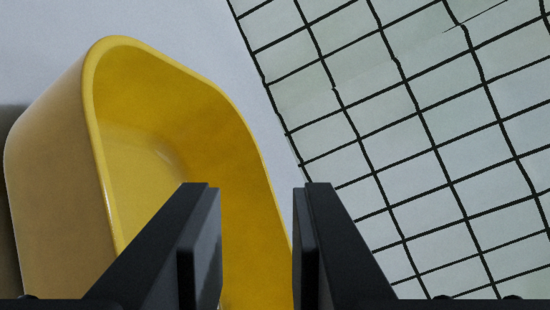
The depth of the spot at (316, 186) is 105 mm.
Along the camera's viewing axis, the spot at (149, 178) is 281 mm out.
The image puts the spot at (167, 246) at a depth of 72 mm.
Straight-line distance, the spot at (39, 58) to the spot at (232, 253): 167 mm.
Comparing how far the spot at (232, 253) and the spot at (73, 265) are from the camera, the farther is the spot at (232, 253).
